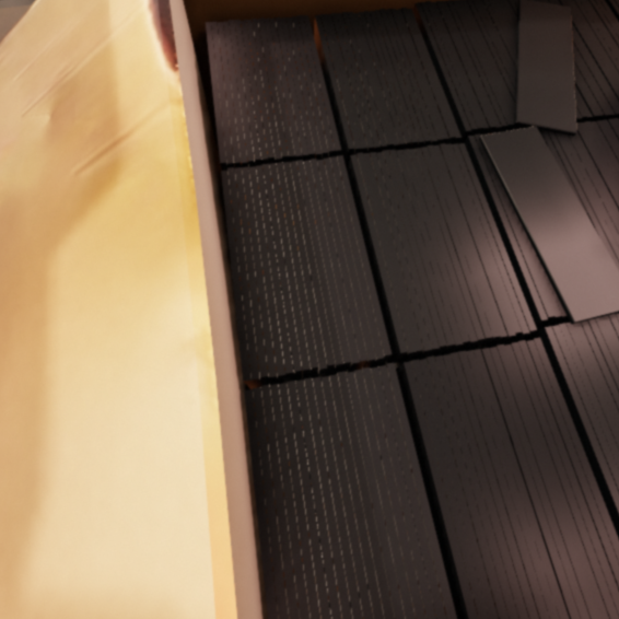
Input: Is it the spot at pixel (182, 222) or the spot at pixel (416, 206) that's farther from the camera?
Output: spot at pixel (416, 206)
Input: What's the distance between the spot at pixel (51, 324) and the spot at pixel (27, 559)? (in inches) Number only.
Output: 2.4
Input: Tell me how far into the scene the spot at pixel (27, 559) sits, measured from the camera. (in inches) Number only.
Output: 4.1
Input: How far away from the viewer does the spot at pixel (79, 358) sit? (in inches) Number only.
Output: 4.4
